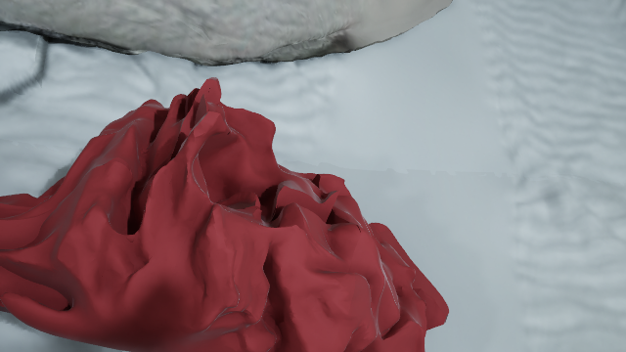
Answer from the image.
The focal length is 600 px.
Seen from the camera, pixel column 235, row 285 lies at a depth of 0.24 meters.
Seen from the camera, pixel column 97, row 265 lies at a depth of 0.25 meters.
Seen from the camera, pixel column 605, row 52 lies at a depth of 0.67 meters.
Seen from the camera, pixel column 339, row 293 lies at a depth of 0.27 meters.
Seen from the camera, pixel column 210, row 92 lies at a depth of 0.29 meters.
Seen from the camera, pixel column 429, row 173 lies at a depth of 0.50 meters.
